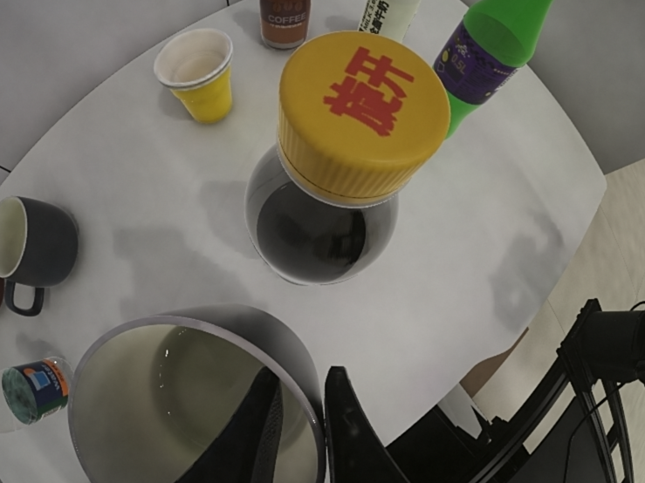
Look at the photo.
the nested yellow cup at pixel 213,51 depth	24.2 centimetres
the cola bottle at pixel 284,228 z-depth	8.6 centimetres
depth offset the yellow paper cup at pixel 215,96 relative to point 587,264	-89.4 centimetres
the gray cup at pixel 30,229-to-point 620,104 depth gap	11.3 centimetres
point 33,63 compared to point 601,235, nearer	point 33,63
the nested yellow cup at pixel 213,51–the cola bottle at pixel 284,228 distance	26.2 centimetres
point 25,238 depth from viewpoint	16.9 centimetres
